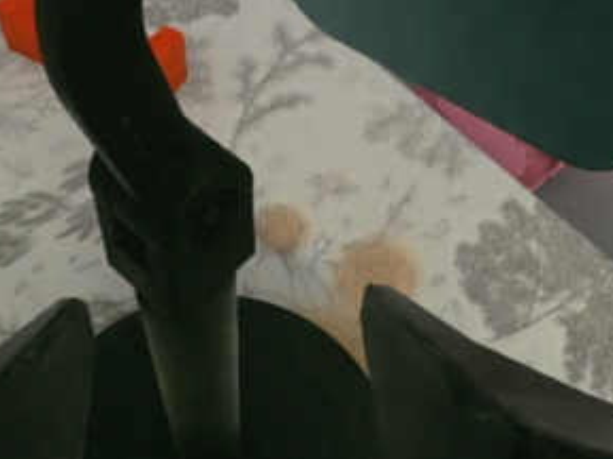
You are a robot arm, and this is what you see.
Query: Is it the point at x=190, y=302 or the point at x=567, y=5 that's farther from the camera?
Result: point at x=190, y=302
Query: Which has the lower depth value, the point at x=456, y=175 or the point at x=105, y=389?
Result: point at x=105, y=389
Query: How far back from the lens is the point at x=345, y=334? (in inches) No need to be exact.
Result: 10
Query: The point at x=43, y=128 — depth? (in inches) No need to be exact.
Result: 12
